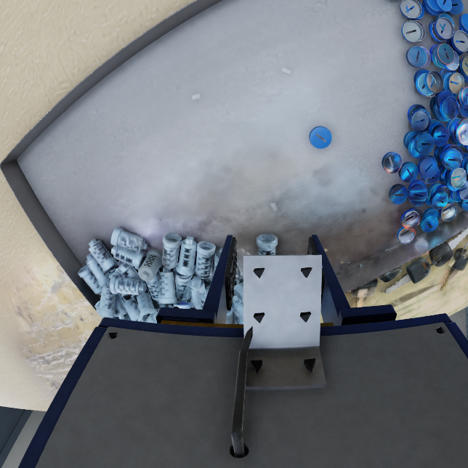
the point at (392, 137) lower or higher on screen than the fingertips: Higher.
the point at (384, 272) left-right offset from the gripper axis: Right by 4 in.
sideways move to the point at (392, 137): Right by 4 in.
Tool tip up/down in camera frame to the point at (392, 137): Up.
